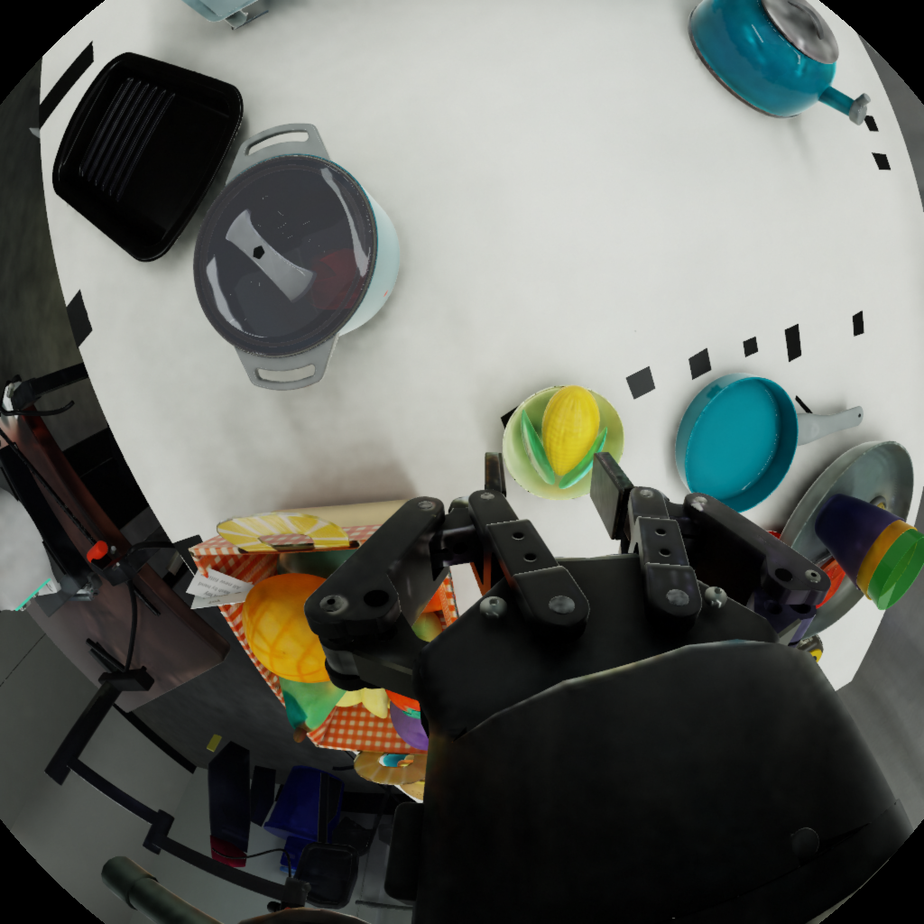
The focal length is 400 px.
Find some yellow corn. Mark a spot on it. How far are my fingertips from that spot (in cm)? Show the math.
Where the fingertips would meet: pixel (547, 472), depth ≈ 17.2 cm
Yellow corn: pixel (578, 446), depth ≈ 22.8 cm
Ahead = object depth − fingertip depth = 22.8 − 17.2 = 5.6 cm
Right of the fingertips ≈ 3.1 cm
Down from the fingertips ≈ -1.4 cm
Total distance = √(ahead² + right² + down²) = √(5.6² + 3.1² + (-1.4)²) = 6.6 cm
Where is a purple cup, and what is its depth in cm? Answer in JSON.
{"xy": [840, 535], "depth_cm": 25.0}
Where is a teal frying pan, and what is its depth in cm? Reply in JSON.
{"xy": [743, 431], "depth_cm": 27.4}
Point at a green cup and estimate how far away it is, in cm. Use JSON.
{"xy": [884, 595], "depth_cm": 21.0}
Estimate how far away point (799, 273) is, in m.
0.219
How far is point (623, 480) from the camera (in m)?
0.140
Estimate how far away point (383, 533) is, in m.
0.109
